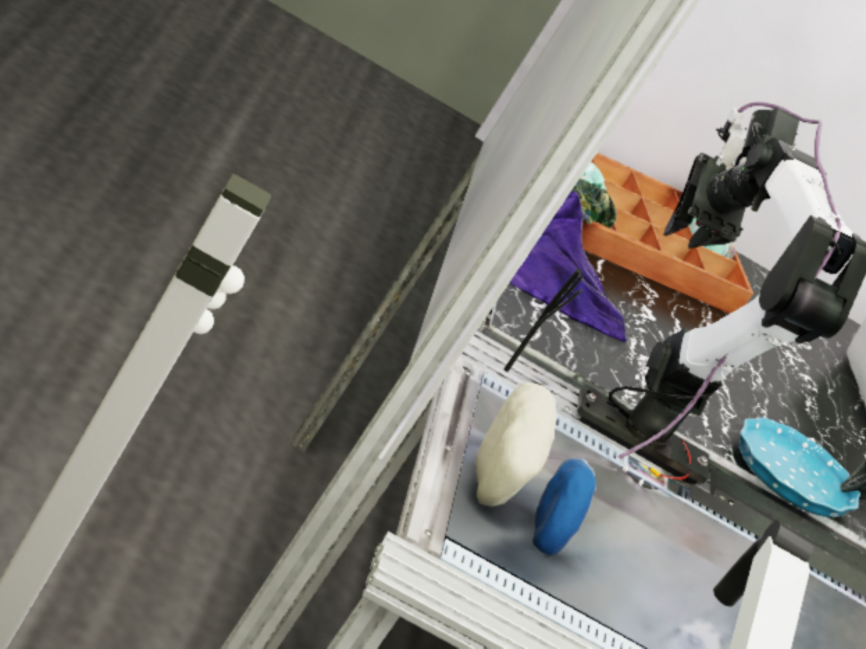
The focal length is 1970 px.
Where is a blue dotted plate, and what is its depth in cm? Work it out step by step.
Pixel: (801, 487)
Opposite edges: (741, 431), (856, 508)
Span in the image = sqrt((856 - 741)^2 + (508 - 431)^2) = 138 px
Physical span: about 19.2 cm
Depth = focal length * physical span / span in the image = 1970 * 19.2 / 138 = 274.1 cm
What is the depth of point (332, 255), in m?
4.252
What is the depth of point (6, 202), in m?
3.738
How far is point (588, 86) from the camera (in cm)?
242.8
